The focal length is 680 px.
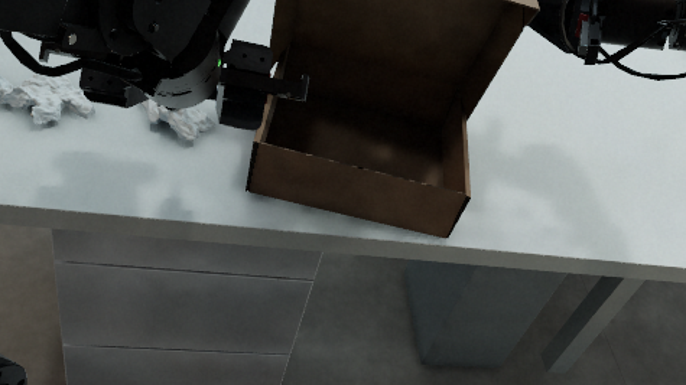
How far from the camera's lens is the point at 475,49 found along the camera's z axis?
2.295ft

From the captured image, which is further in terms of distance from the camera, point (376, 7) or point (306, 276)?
point (306, 276)

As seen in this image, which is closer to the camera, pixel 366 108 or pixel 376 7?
pixel 376 7

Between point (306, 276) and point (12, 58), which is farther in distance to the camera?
point (306, 276)

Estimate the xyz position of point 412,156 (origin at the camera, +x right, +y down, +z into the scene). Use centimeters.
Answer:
(7.8, -3.9, 74.6)

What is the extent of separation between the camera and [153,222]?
0.604 m

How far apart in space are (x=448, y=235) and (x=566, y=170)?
0.226 m

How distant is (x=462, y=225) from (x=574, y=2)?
0.772 ft

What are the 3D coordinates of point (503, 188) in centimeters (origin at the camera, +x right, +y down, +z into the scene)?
(18.0, -0.4, 74.8)

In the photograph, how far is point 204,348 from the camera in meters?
1.082

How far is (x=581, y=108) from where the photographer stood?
2.999 feet

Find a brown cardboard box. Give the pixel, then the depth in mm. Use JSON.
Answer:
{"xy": [400, 69], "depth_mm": 756}

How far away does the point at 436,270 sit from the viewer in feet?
4.689

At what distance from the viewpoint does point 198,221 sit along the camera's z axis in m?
0.610

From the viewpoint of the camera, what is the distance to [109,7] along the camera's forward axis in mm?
286

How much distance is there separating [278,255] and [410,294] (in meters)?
0.697

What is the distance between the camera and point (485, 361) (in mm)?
1474

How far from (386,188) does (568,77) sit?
473 millimetres
